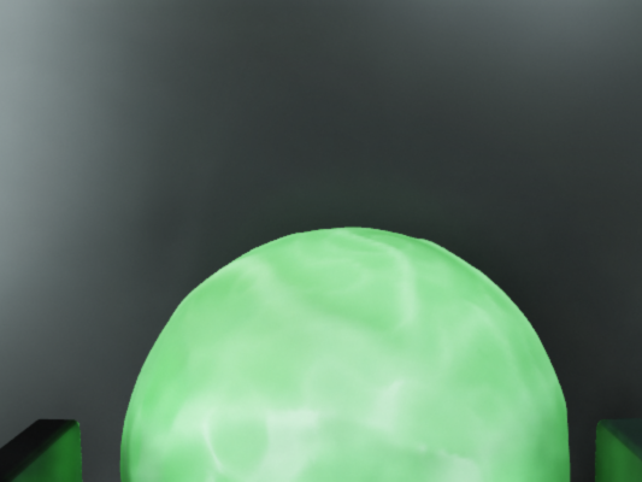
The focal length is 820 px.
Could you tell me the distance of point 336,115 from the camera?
17.8 centimetres

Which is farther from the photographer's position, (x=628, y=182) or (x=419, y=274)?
(x=628, y=182)

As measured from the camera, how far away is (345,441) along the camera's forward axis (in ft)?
0.36

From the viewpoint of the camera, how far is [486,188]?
0.584 ft

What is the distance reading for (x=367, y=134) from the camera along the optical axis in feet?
0.58

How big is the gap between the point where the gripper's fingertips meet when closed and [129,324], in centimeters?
5.9

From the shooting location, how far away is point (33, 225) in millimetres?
182

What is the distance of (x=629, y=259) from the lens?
0.585ft

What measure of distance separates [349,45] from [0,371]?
0.346 feet

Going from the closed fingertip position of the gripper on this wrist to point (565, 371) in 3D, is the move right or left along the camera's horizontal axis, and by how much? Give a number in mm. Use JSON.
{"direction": "right", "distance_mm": 51}

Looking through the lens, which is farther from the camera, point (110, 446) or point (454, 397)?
point (110, 446)

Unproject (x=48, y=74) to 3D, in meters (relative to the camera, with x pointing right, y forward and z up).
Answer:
(-0.058, 0.179, 0.036)

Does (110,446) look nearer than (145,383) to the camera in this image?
No

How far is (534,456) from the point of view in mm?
117

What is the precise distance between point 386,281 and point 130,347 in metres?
0.08

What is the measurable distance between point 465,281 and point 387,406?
29 millimetres

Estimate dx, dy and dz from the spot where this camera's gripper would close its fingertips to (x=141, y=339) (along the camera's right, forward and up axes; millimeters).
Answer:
(-43, 31, 17)

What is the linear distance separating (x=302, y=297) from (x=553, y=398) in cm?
4.2

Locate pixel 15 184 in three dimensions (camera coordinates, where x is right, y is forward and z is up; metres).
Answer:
(-0.067, 0.182, 0.012)

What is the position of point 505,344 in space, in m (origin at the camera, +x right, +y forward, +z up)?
(0.028, 0.122, -0.015)

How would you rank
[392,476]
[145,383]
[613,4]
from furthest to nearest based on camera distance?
[613,4], [145,383], [392,476]

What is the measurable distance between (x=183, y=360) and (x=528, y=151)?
9.1 centimetres

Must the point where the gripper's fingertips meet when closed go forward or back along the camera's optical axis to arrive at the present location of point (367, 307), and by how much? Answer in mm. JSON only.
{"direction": "back", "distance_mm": 34}

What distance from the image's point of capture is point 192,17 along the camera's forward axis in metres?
0.18

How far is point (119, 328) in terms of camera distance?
0.603 feet

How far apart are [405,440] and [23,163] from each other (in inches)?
4.45

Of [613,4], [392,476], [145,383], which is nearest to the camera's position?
[392,476]
